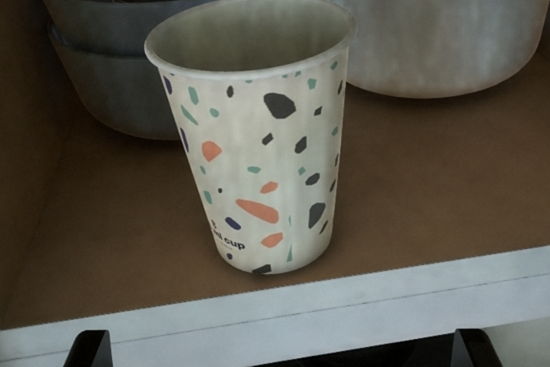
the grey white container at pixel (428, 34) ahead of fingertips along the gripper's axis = 0.233 metres
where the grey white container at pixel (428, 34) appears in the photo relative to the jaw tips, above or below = Above
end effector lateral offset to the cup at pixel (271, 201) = 0.005 metres to the left
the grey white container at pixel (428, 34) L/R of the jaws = Right
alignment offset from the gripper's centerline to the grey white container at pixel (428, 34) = 0.090 metres to the right, 0.040 metres up
